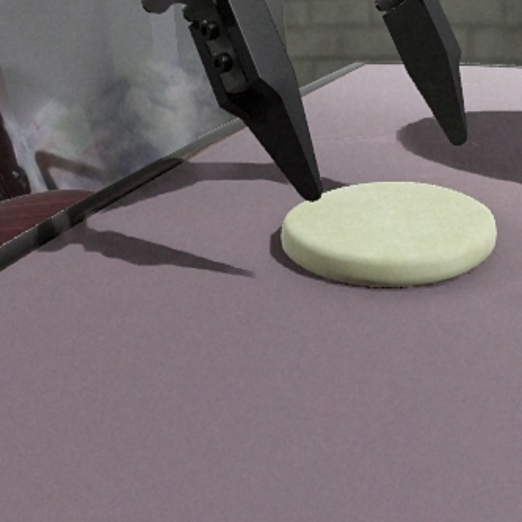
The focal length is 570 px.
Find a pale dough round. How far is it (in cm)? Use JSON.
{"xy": [337, 226], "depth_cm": 18.2}
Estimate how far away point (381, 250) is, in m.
0.162
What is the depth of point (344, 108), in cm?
44.9
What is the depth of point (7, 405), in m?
0.122
